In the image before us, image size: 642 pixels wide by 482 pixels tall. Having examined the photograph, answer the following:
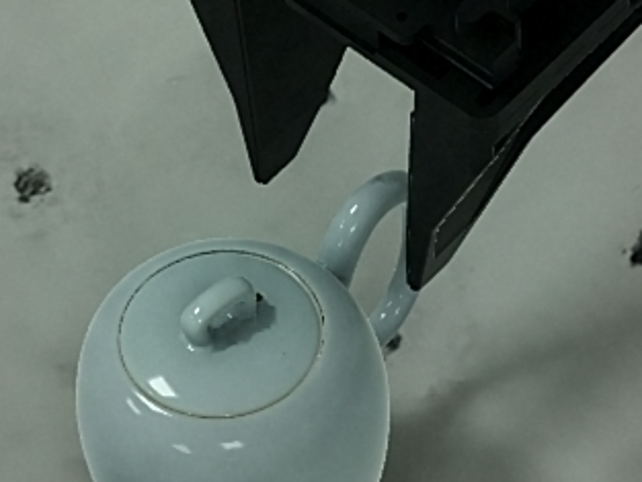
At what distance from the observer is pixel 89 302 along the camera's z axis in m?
1.73

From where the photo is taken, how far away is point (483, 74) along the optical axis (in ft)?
5.13

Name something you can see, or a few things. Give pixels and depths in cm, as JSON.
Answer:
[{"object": "pale blue teaware", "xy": [212, 333], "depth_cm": 162.5}]

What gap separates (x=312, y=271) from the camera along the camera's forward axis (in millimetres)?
1641

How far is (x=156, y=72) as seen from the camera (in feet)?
5.80

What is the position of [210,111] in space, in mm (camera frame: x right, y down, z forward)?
(-27, -31, 1761)

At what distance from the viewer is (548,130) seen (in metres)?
1.75

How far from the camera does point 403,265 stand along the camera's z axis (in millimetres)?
1684

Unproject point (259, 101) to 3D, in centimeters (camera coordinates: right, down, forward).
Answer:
(-1.4, -3.1, 163.5)

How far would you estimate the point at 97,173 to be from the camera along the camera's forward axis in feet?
5.75

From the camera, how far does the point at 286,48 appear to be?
1.63 meters

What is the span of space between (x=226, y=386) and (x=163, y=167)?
0.14m
